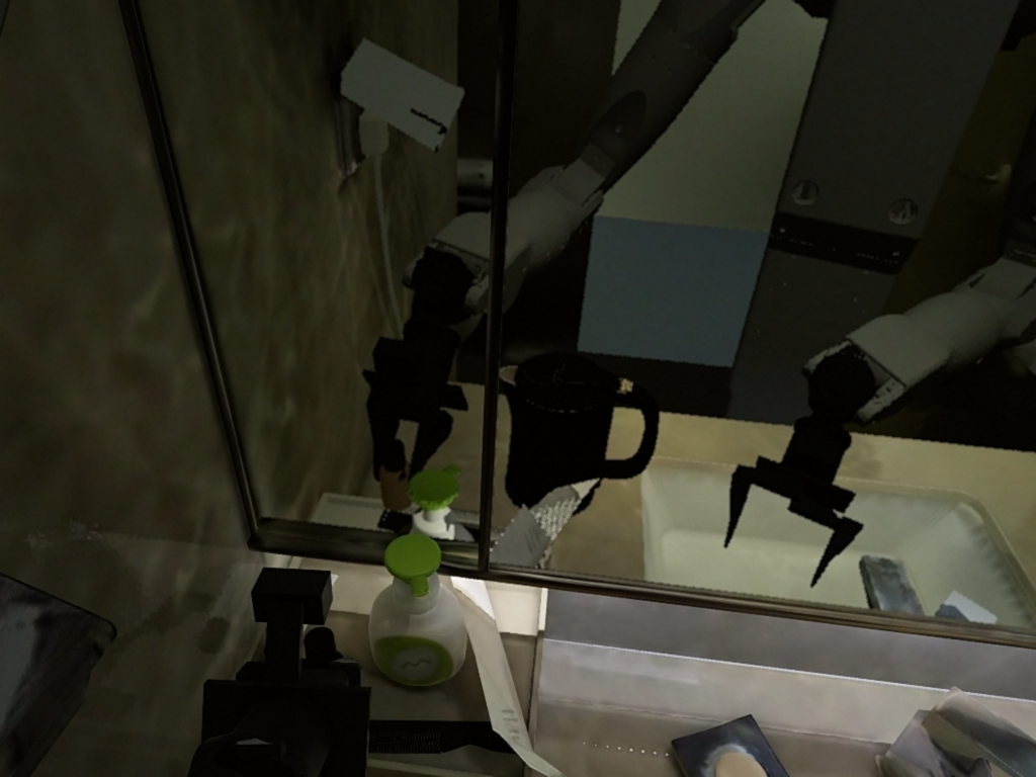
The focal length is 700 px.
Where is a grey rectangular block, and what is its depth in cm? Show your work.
Pixel: (974, 731)
Opposite edges: (966, 766), (1000, 716)
Size in pixels = √((1000 − 966)² + (766 − 716)²) = 60 px
Actual size ≈ 5.0 cm
Distance from the camera = focal length × actual size ÷ size in pixels = 700 × 5.0 ÷ 60 = 58.3 cm
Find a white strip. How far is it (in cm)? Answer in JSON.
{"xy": [500, 684], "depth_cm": 57.1}
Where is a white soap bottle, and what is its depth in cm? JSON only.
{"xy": [395, 628], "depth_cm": 56.6}
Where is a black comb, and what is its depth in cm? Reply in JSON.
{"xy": [483, 729], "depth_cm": 57.5}
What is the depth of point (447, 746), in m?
0.563
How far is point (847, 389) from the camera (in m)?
0.448
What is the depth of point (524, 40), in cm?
34.9
